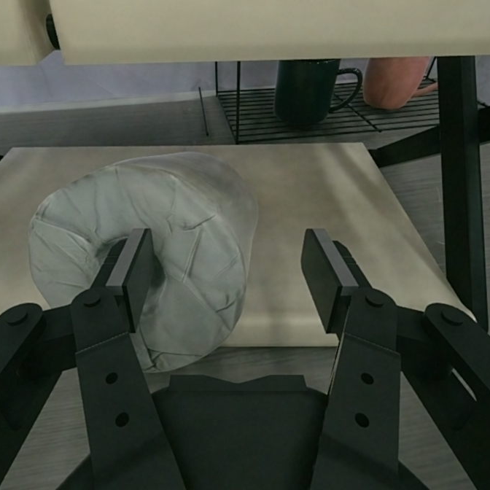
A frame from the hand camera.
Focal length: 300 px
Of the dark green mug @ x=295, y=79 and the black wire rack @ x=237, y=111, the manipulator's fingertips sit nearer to the black wire rack.
